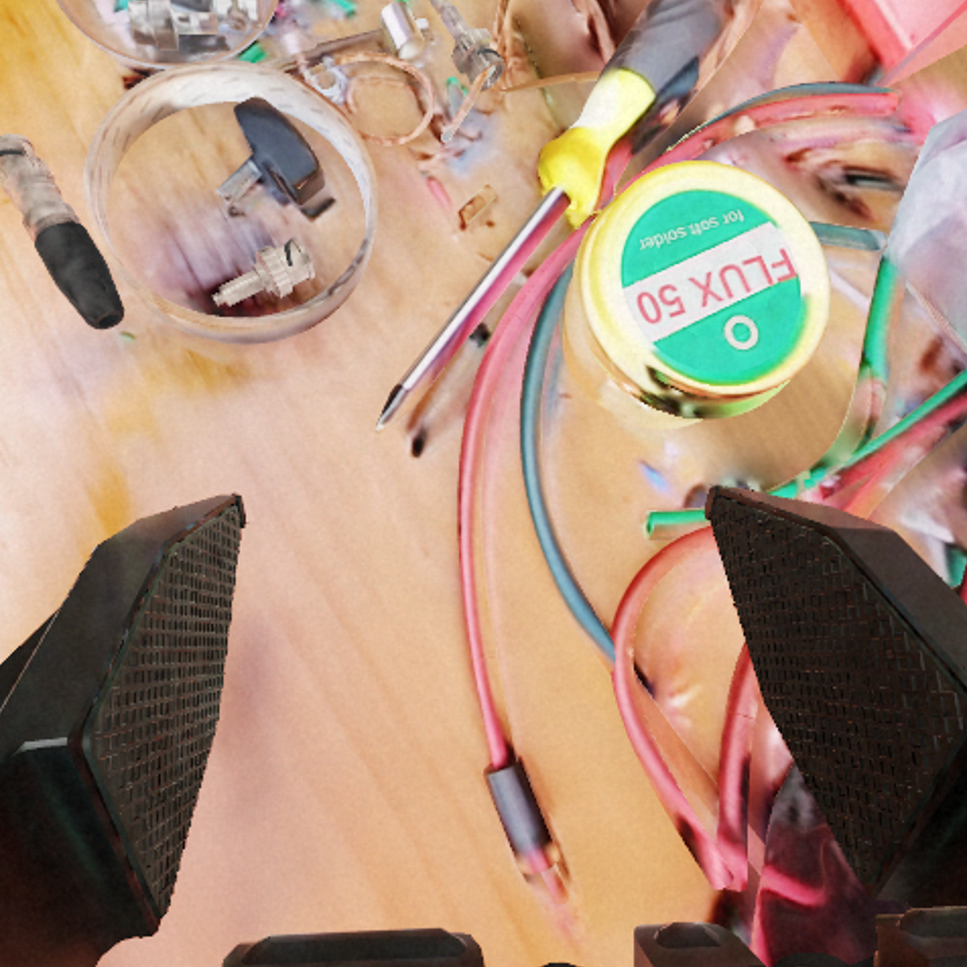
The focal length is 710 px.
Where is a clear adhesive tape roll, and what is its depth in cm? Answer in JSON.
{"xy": [175, 84], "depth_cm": 21.1}
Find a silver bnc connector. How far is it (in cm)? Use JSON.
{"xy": [285, 256], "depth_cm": 21.0}
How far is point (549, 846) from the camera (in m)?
0.199
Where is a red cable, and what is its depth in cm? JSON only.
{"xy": [514, 801], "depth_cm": 19.8}
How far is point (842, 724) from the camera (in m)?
0.074
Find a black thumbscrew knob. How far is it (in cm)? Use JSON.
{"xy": [281, 169], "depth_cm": 21.5}
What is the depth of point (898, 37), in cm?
24.2
